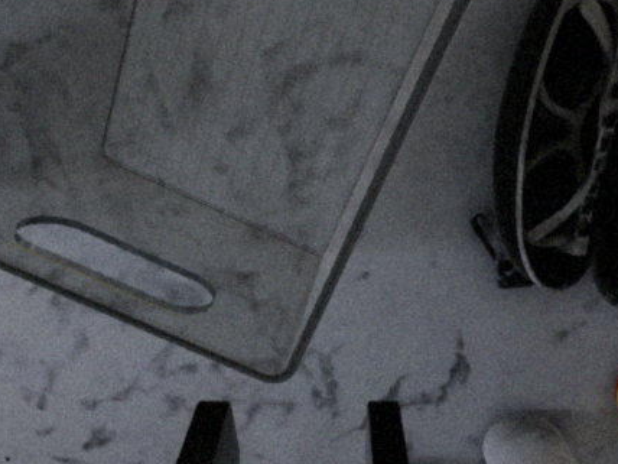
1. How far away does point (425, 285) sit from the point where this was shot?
25.4 centimeters.
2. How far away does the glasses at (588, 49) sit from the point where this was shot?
19.4 centimeters.
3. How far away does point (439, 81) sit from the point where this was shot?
22.5 centimeters.
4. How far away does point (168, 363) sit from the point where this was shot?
29.7 centimeters.
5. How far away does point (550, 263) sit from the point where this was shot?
22.8 centimeters.
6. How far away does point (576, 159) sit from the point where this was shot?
21.2 centimeters.
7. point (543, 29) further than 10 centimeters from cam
Yep.
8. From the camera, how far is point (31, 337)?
30.9 centimeters.
